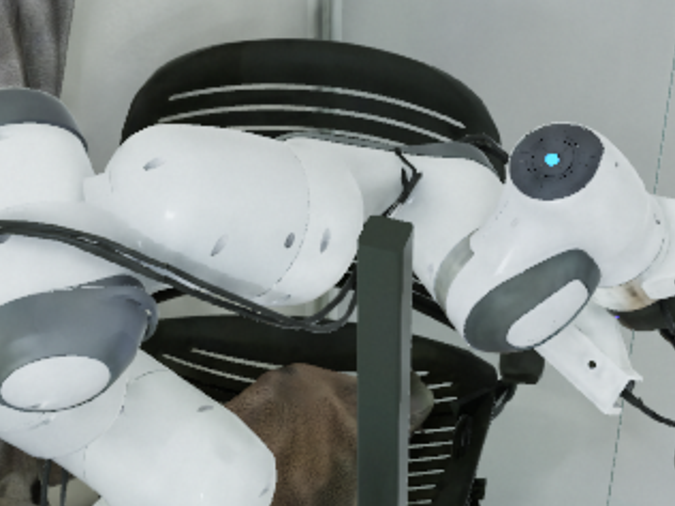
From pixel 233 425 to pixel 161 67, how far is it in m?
0.924

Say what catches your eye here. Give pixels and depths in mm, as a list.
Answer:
- black chair [261,62]: 2480 mm

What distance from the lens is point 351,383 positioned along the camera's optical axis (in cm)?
258.2

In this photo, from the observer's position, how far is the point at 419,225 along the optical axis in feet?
5.267

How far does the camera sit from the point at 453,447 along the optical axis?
2550 mm

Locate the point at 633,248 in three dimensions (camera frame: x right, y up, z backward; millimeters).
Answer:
(223, 3, -1593)

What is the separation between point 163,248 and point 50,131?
0.113 meters

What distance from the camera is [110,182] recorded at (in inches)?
53.29

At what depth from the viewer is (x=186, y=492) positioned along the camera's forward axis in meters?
1.581

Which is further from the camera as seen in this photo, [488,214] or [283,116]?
[283,116]

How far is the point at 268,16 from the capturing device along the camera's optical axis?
2654mm

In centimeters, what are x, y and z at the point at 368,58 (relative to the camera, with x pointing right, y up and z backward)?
(3.6, 22.6, -247.2)

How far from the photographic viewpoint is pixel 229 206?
4.407 ft

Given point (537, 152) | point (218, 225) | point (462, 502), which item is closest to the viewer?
point (218, 225)

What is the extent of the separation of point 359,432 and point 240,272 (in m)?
0.175

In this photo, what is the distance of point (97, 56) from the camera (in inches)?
98.47

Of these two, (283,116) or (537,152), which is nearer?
(537,152)

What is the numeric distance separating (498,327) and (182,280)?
0.958ft
